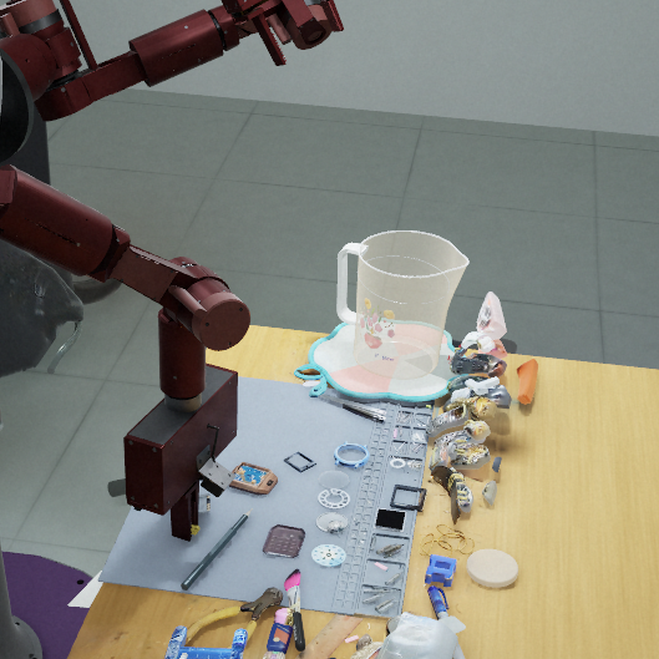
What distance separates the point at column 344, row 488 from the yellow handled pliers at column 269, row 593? ~0.21 m
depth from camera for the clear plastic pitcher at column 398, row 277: ~1.63 m
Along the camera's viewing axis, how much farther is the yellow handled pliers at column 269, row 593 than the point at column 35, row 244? ~0.23 m
